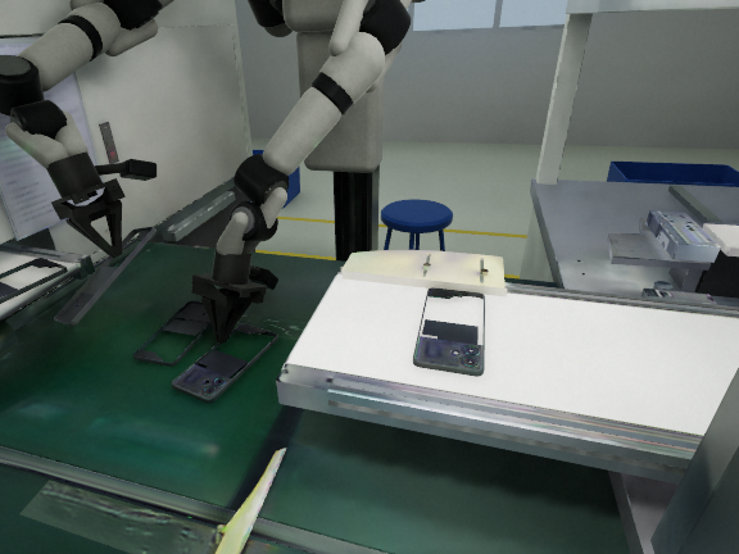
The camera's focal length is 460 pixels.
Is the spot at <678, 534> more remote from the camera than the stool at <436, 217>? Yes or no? no
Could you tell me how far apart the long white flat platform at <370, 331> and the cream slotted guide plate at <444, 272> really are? distance from the long white flat platform at <370, 331> to the cream slotted guide plate at <444, 272> is roughly 6.6 inches
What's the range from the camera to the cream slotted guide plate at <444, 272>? The cream slotted guide plate at <444, 272> lies at roughly 26.8 inches from the camera.
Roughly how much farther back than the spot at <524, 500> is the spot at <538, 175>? Taking the spot at <524, 500> as the reference, the spot at <538, 175> is farther away by 33.2 inches.
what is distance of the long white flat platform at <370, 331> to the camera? The depth of the long white flat platform at <370, 331> is 22.7 inches.
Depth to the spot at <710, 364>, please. From where the picture was taken, the spot at <710, 364> is about 21.0 inches away.
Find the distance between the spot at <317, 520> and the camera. The distance from the camera to the spot at <317, 520> comes out to 18.2 inches.
